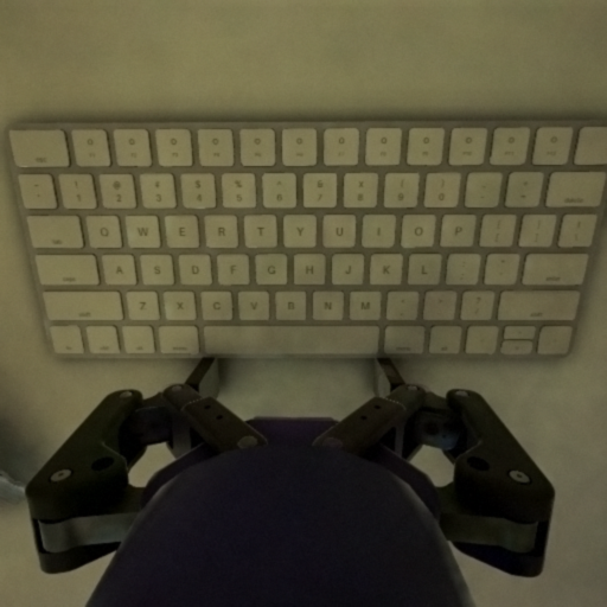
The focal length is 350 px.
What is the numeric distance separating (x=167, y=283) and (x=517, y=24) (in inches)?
7.90

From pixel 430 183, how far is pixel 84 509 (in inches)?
6.95

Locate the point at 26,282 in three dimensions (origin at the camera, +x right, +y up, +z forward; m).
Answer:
(-0.146, 0.011, 0.183)

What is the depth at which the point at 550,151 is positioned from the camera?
0.16m

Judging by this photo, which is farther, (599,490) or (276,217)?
(599,490)

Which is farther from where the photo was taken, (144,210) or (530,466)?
(144,210)

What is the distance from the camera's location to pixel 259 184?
0.16m

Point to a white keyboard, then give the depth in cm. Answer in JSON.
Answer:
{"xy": [314, 250], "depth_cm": 17.1}

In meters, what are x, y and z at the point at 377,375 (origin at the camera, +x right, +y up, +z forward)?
(0.039, -0.038, 0.185)

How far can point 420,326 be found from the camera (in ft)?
0.59

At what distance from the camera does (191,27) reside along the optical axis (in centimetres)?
15.6

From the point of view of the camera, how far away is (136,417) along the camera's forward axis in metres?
0.14

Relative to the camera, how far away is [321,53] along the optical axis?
158mm

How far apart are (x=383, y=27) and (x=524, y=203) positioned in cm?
10.2

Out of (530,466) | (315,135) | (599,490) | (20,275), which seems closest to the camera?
(530,466)

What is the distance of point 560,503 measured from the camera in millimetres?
211

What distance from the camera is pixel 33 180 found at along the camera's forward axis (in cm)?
16.2

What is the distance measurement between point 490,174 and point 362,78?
0.07 m
